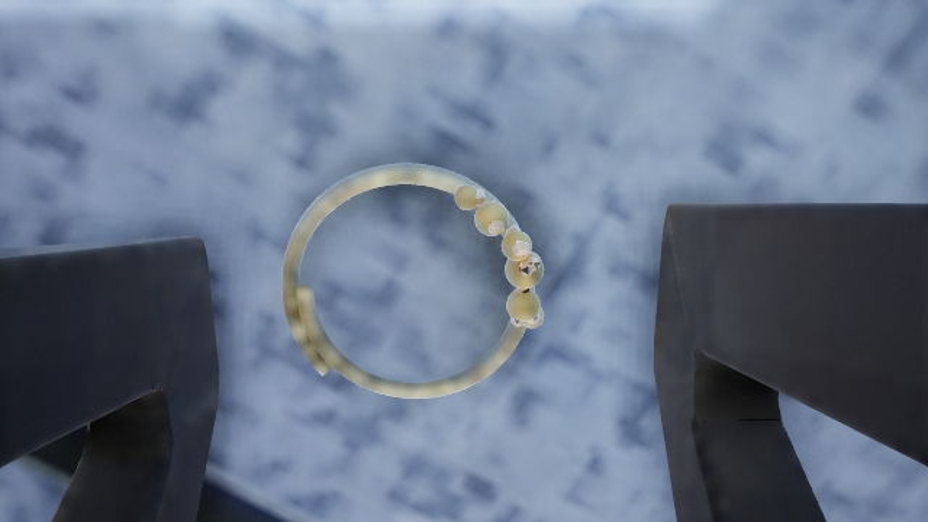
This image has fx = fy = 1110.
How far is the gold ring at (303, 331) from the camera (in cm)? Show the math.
Real size: about 2.2 cm
Edge pixels: (319, 196), (493, 371)
Size in the image = sqrt((493 - 319)^2 + (371 - 196)^2) = 247 px
Distance from the camera = focal length * real size / size in the image = 1110 * 2.2 / 247 = 9.9 cm
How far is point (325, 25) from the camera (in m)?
0.089
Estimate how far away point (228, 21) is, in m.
0.089
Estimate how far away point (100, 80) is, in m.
0.090
